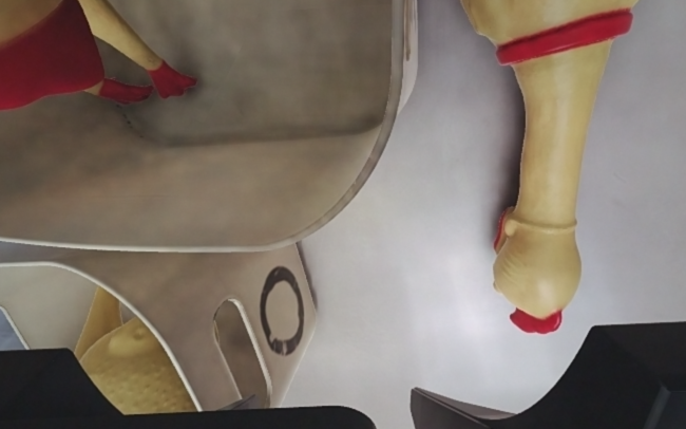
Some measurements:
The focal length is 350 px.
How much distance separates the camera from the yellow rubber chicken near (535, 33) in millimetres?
Roughly 146 millimeters.

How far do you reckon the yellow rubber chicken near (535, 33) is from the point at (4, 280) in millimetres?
Roughly 398 millimeters.

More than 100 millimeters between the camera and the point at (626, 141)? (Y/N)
Y.

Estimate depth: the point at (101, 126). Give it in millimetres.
Roughly 249 millimeters.

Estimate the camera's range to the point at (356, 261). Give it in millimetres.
Roughly 276 millimeters.

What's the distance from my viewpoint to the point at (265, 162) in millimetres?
Roughly 195 millimeters.

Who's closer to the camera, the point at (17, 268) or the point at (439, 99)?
The point at (439, 99).

